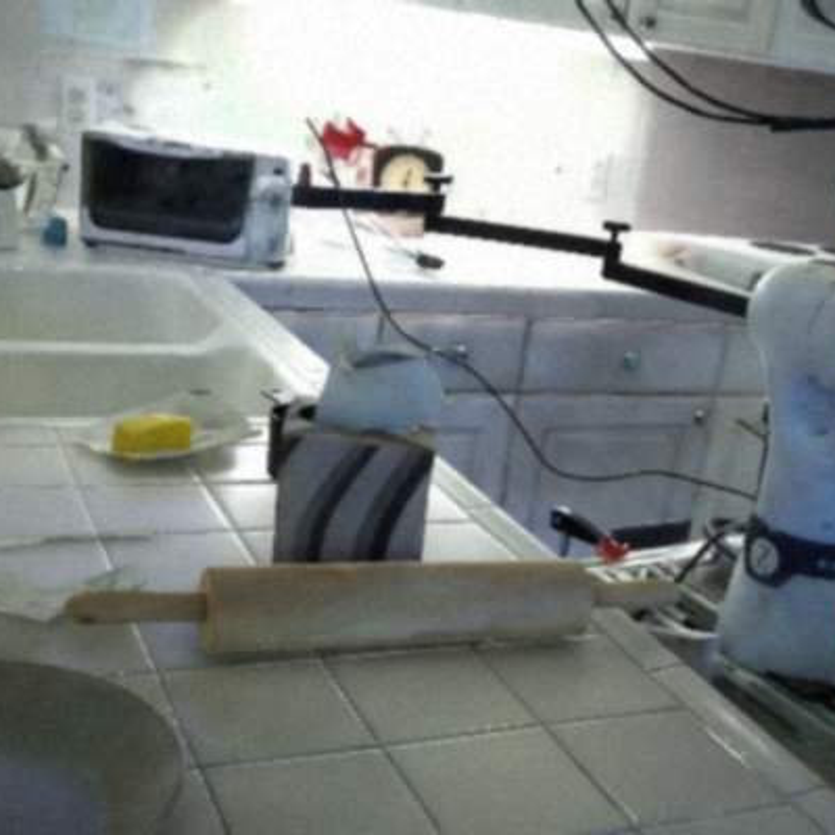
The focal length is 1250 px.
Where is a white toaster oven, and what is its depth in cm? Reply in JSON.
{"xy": [243, 193], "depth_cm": 214.7}
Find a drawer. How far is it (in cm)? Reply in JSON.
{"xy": [581, 355], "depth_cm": 243.9}
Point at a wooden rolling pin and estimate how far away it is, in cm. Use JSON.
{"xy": [234, 595], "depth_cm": 80.8}
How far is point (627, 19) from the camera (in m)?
2.601
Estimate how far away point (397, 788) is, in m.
0.708
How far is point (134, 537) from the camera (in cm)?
99.7
